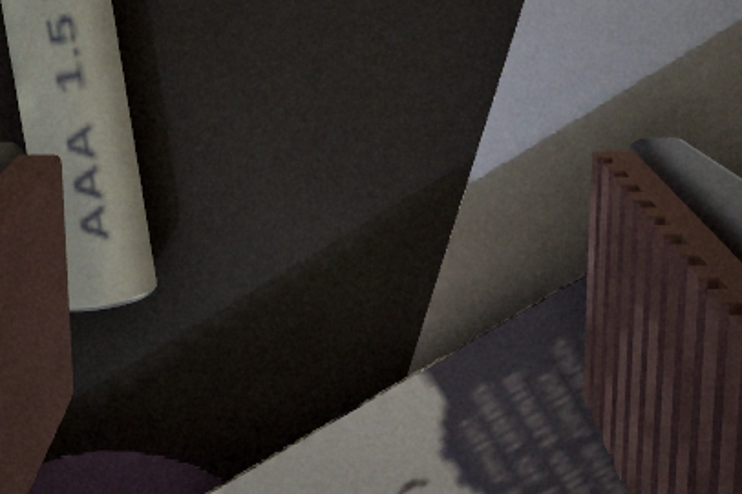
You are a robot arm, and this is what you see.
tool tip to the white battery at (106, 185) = 3.5 cm
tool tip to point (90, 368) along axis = 3.5 cm
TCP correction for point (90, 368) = 2.5 cm left, 2.1 cm down
